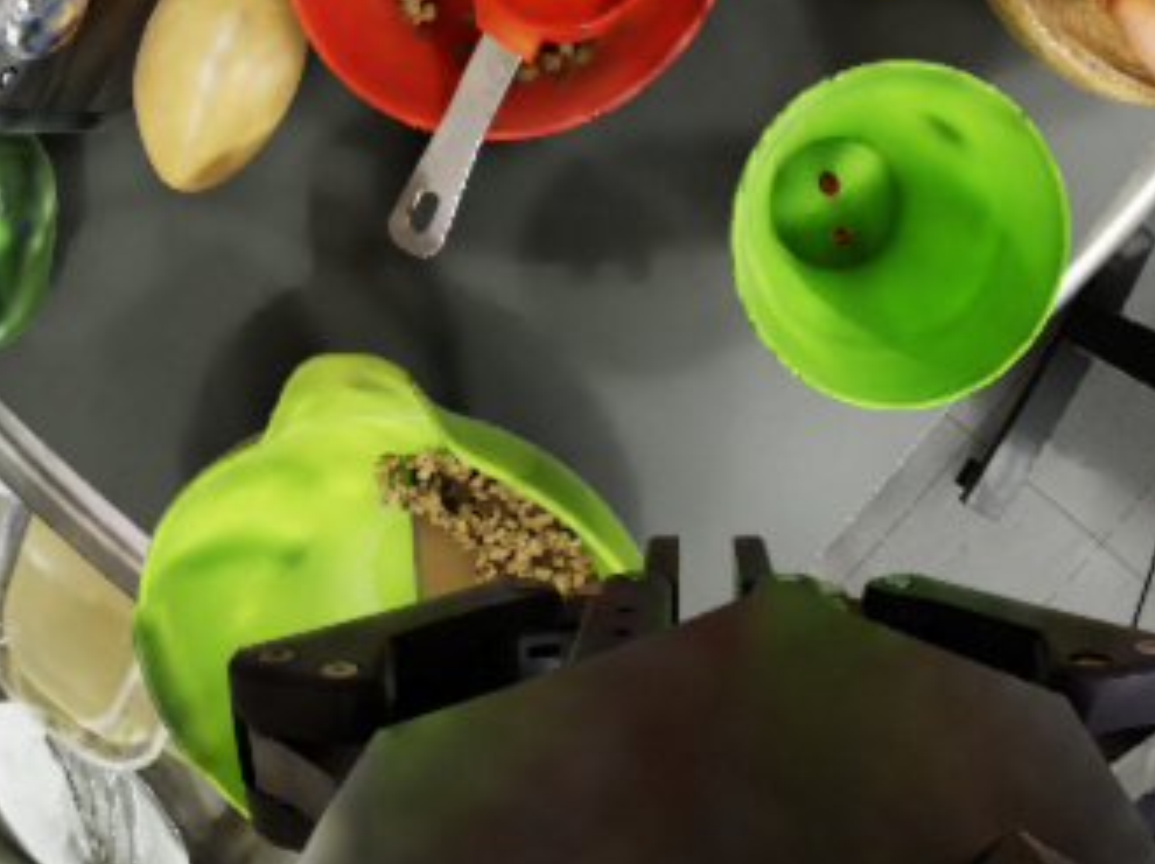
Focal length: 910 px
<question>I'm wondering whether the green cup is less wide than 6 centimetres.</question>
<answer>no</answer>
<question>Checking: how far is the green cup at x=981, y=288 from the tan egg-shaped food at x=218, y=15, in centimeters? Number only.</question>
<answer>24.5</answer>
